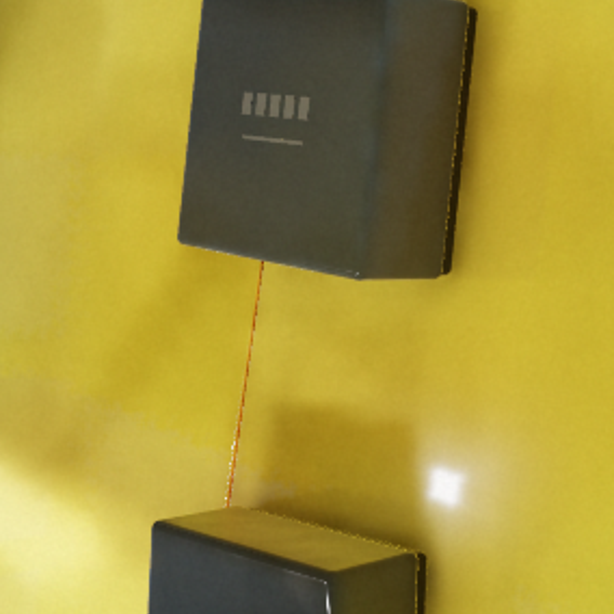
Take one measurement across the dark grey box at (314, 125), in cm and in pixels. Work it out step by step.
Actual size ~ 12.0 cm
Edge pixels: (190, 112), (464, 141)
Size in pixels = sqrt((464 - 190)**2 + (141 - 112)**2) = 276 px
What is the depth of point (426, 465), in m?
0.539
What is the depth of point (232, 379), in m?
0.621
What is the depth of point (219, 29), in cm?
55.8
